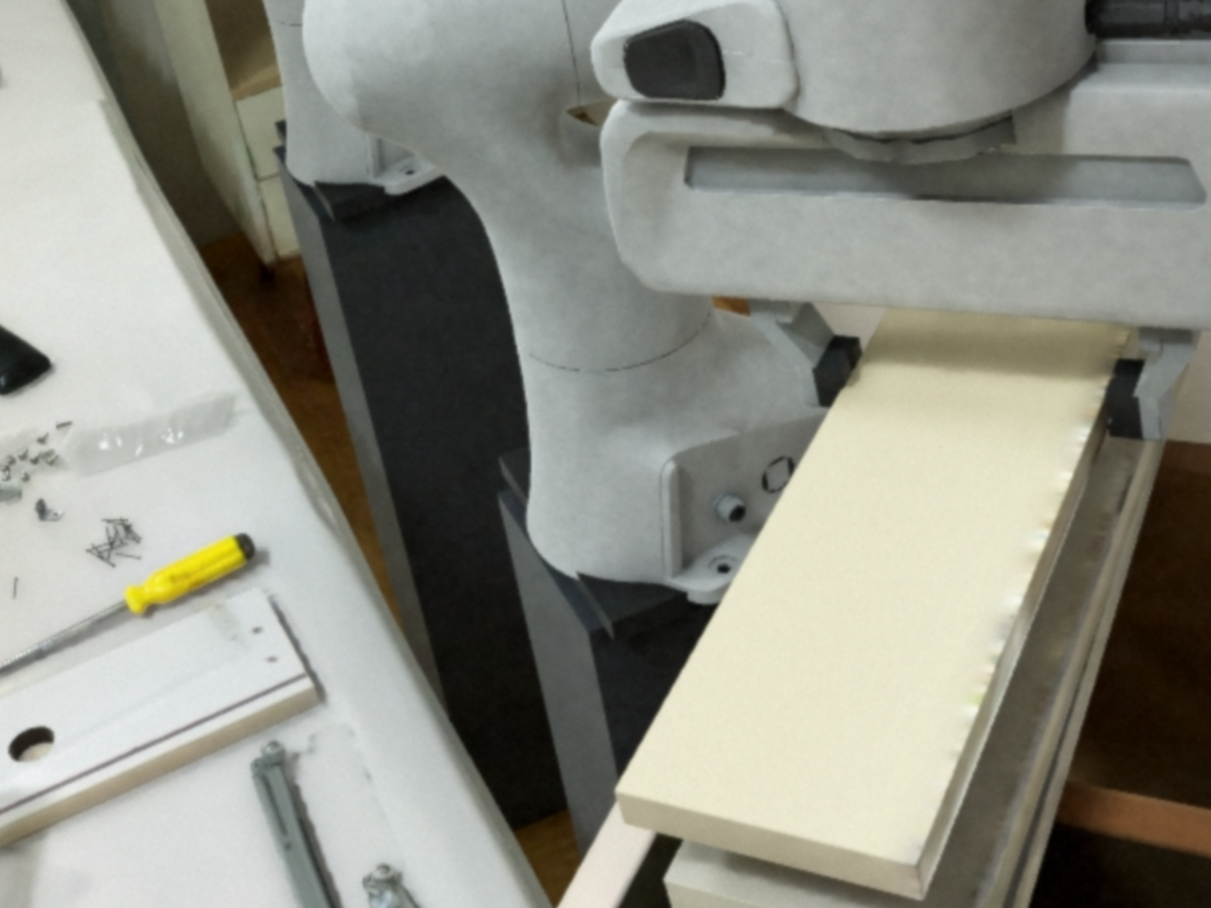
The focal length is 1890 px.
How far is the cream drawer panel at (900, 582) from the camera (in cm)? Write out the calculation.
Physical span: about 7.8 cm
Edges: (764, 529), (1028, 632)
Apparent span = sqrt((1028 - 764)^2 + (632 - 529)^2) = 283 px
Distance from the camera = focal length * physical span / apparent span = 1890 * 7.8 / 283 = 52.1 cm
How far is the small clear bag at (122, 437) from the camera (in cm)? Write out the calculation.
Physical span: about 13.2 cm
Edges: (62, 455), (228, 407)
Apparent span = sqrt((228 - 62)^2 + (455 - 407)^2) = 173 px
Distance from the camera = focal length * physical span / apparent span = 1890 * 13.2 / 173 = 144.2 cm
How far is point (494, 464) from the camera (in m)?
1.671
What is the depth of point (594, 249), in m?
0.962
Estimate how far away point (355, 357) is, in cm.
157.6
